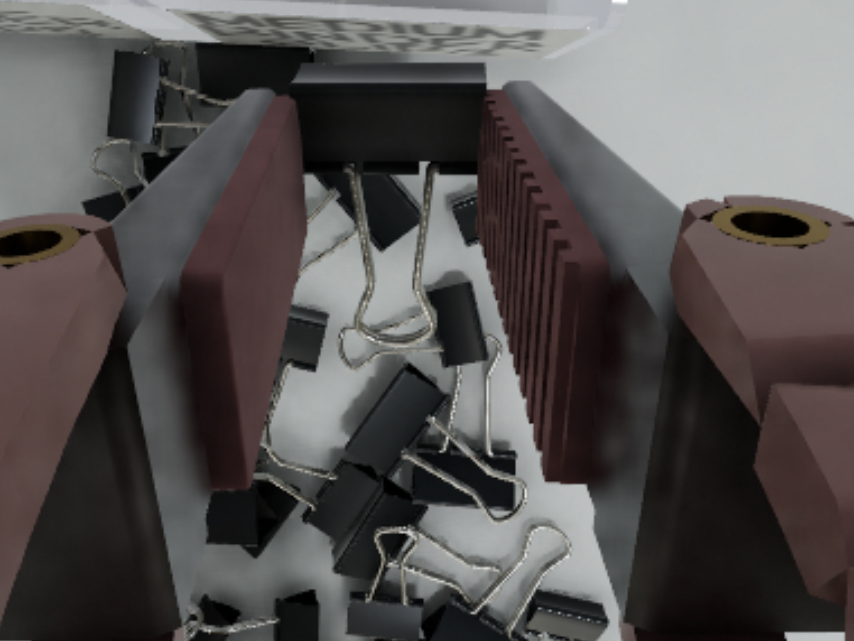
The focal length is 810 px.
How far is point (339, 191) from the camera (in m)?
0.19
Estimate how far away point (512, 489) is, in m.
0.20
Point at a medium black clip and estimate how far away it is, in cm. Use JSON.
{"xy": [373, 128], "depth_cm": 10.6}
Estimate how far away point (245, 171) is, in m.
0.08
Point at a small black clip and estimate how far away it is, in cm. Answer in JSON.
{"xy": [550, 619], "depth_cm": 20.7}
